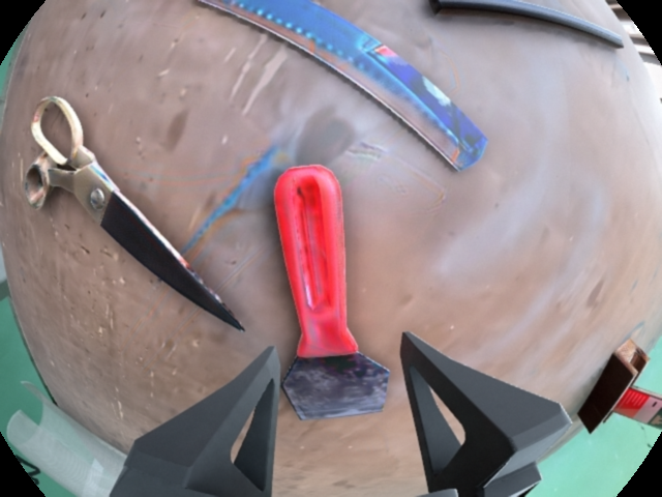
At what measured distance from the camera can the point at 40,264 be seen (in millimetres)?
130

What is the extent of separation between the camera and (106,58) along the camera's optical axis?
0.083m

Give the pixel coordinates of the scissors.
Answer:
(152, 244)

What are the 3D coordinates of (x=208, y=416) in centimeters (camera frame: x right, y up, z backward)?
(-3.2, -4.4, -5.2)

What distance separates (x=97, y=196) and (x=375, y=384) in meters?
0.214

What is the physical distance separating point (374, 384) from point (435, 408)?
9.2cm

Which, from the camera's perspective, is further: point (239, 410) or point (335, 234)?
point (335, 234)

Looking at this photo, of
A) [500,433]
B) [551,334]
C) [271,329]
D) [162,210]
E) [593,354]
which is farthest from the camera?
[593,354]

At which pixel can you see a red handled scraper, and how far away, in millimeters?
(341, 379), 162 millimeters

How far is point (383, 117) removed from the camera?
0.110 m

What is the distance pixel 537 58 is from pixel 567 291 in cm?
18.0

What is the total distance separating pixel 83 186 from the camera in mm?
99

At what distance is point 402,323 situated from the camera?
15.3 centimetres

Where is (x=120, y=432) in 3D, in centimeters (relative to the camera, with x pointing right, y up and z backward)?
(-32.4, -28.3, -23.4)

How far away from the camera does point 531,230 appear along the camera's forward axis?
0.133m

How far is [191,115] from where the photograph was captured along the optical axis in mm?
105

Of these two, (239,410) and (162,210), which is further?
(162,210)

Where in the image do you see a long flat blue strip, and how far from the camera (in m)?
(354,63), 0.097 m

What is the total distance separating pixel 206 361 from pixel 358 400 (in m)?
0.118

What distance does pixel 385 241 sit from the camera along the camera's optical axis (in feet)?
0.435
